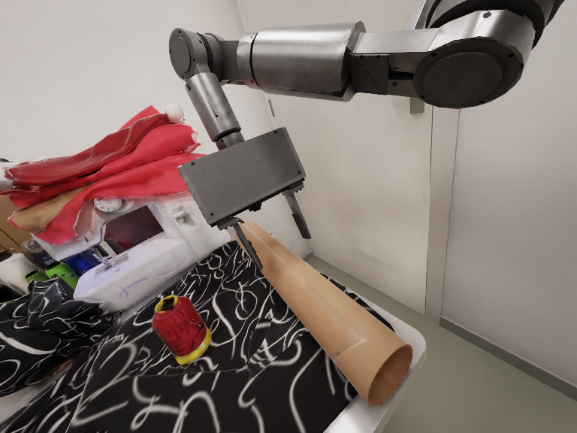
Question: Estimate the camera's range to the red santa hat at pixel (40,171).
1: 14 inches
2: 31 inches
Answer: 1

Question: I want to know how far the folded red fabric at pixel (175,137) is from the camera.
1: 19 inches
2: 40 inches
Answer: 1

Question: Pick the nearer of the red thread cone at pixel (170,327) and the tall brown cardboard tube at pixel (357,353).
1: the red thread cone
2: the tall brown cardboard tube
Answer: 2

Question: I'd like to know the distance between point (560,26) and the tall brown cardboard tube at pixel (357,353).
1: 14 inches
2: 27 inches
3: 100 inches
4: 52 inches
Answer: 2

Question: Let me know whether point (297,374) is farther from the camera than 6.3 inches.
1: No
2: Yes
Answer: 2

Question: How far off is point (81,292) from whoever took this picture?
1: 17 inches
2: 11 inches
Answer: 1

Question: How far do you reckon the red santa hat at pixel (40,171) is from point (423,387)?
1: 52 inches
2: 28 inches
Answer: 1

